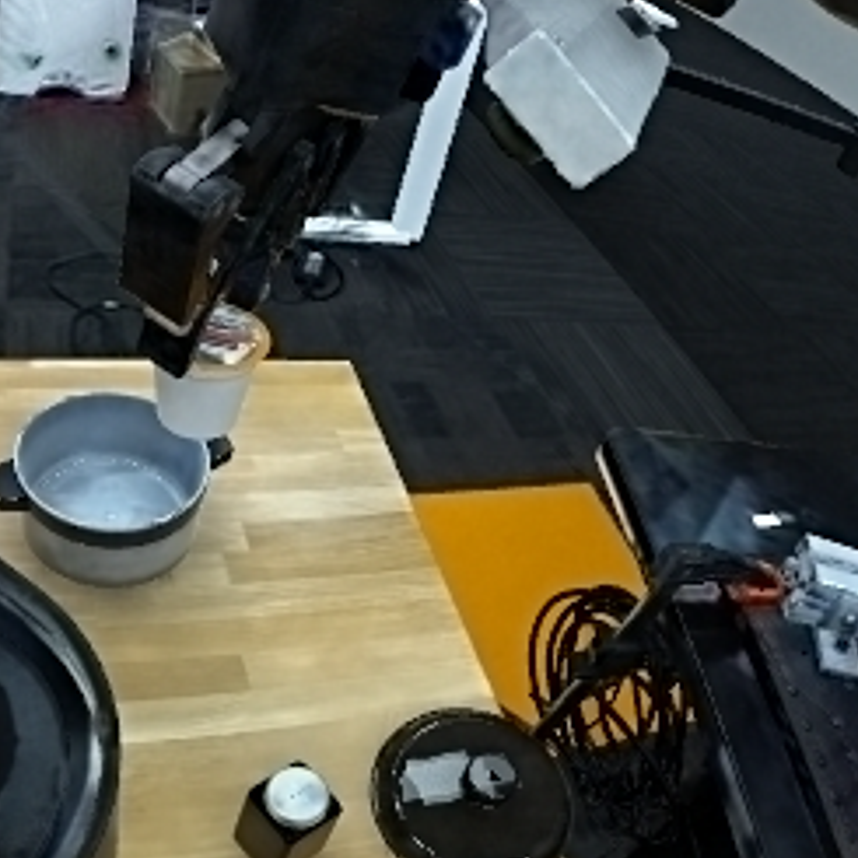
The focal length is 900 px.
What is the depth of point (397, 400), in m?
1.980
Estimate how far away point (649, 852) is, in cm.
61.1
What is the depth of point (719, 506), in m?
0.626
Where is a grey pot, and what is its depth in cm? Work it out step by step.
Pixel: (96, 478)
Edge pixels: (14, 441), (195, 531)
Size in the image = √((195 − 14)² + (531 − 441)²) = 202 px
True size ≈ 12.7 cm
Depth = focal length × true size ÷ size in the image = 900 × 12.7 ÷ 202 = 56.6 cm
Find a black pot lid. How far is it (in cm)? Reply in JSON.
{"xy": [464, 782], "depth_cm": 45.4}
